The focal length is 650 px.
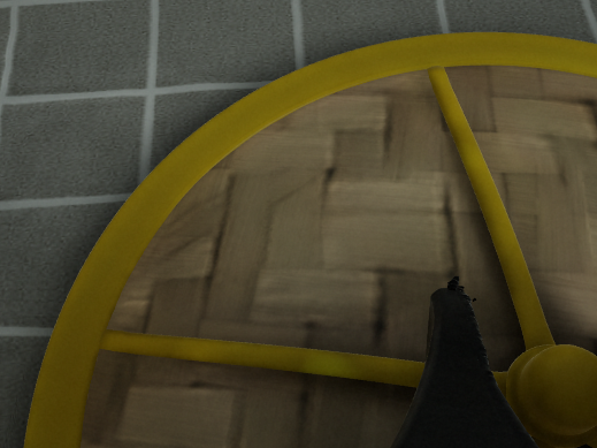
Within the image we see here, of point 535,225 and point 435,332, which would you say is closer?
point 435,332

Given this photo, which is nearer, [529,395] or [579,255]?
[529,395]

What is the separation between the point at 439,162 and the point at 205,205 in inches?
2.32

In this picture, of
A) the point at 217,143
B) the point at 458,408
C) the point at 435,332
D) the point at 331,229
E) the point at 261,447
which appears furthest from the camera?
the point at 217,143

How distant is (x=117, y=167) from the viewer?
0.626ft

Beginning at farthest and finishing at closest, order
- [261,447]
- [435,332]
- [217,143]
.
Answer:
1. [217,143]
2. [261,447]
3. [435,332]

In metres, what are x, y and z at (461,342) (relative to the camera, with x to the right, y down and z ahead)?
(0.024, 0.017, 0.095)

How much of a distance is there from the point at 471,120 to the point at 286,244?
0.058 m

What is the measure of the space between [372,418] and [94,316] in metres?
0.070

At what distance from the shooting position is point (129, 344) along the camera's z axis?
0.483 ft

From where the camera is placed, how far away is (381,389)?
0.129 m

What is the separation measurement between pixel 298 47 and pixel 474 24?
0.058 metres

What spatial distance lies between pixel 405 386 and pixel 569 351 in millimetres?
32

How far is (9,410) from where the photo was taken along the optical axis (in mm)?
161

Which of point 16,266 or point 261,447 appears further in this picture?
point 16,266

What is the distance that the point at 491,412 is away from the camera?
0.251 feet

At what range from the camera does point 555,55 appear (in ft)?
0.591

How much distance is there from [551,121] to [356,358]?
3.27 inches

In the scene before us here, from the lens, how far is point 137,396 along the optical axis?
0.467ft

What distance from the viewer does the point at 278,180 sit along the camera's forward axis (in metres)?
0.163

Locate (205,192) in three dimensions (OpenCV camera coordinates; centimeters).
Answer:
(-2.4, -0.8, 16.6)

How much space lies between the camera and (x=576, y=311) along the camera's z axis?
133 mm

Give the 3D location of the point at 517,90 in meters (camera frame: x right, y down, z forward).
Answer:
(0.058, -0.036, 0.174)
